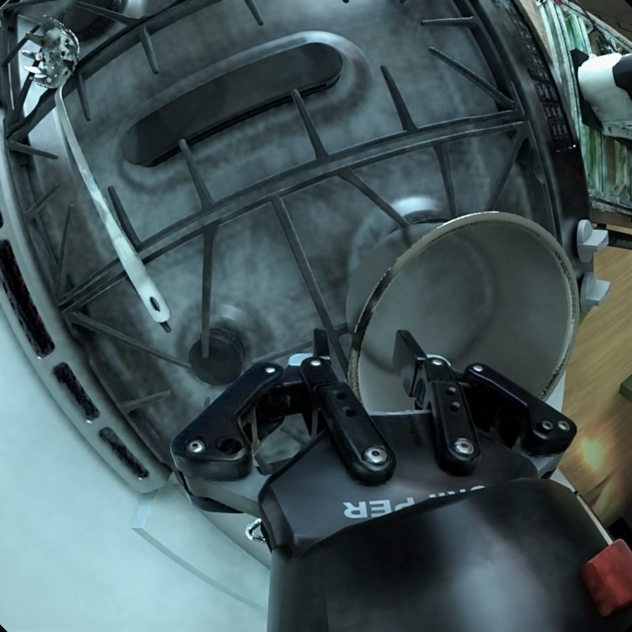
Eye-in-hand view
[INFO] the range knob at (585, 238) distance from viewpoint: 247 millimeters
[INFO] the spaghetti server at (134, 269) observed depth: 227 millimeters
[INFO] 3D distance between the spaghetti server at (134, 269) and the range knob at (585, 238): 470 millimeters
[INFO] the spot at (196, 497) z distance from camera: 76 millimeters
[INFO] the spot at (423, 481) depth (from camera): 68 millimeters
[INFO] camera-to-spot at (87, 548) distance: 203 millimeters
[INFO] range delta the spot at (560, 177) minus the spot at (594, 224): -918 millimeters
